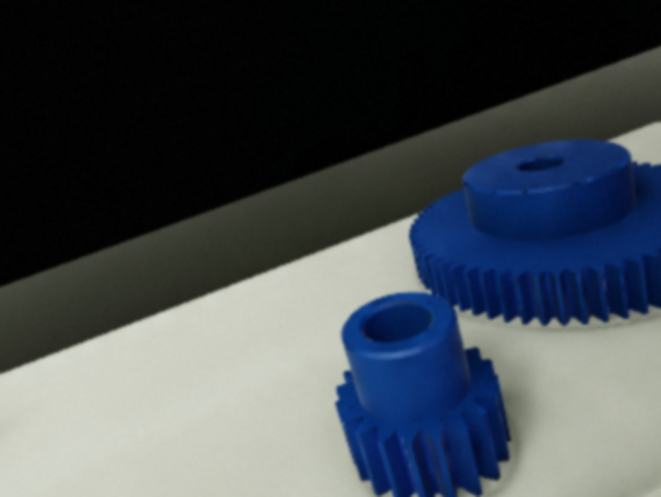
> Please verify whether the lens is less than 190 mm from the large blue gear at pixel (x=628, y=223).
1) No
2) Yes
2
> The spot at (x=261, y=431) is how far from the camera?
1) 44 mm
2) 87 mm
3) 23 mm
2
> The spot at (x=654, y=214) is how far from the camera?
1) 99 mm
2) 862 mm
3) 203 mm
4) 418 mm
1
> From the camera, how far is the spot at (x=574, y=217)?
1) 205 mm
2) 141 mm
3) 97 mm
3
> Can you measure the spot at (x=591, y=331) to the large blue gear at pixel (x=628, y=223)?
1) 45 mm
2) 24 mm
3) 13 mm
2
> how far the spot at (x=637, y=254) from the spot at (x=654, y=214)
(in mm)
17 mm
